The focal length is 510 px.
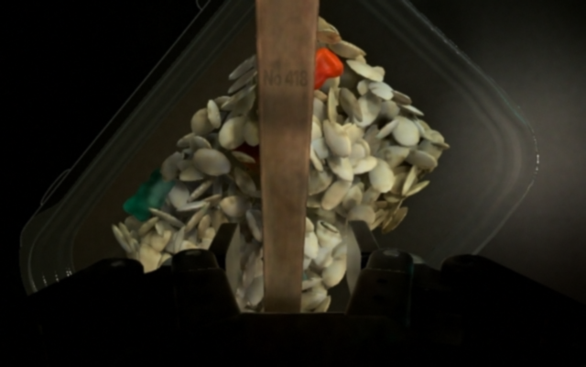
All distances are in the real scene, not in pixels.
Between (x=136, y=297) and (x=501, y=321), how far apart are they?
9.3 centimetres

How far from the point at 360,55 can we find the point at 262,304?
12.9cm

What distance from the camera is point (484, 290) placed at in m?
0.122

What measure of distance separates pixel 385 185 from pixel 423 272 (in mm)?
94

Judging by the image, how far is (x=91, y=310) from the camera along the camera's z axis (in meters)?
0.130

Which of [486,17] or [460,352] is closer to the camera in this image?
[460,352]

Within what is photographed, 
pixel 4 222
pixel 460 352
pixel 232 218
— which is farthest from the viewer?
pixel 4 222

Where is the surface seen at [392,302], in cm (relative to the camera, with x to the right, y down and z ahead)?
(2.0, 2.3, 10.0)

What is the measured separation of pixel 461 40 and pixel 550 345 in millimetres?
188

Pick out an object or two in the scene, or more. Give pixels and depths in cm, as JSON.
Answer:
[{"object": "wooden spoon", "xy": [291, 137], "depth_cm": 17.9}]

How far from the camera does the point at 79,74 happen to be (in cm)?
25.0

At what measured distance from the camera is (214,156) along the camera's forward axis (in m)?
0.223

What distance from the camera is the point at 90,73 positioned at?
250mm

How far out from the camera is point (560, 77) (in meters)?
0.251

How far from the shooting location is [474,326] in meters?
0.131

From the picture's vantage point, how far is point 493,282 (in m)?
0.120

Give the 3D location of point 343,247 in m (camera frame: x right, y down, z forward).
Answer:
(0.023, 0.029, 0.233)

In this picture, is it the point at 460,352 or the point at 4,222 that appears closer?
the point at 460,352
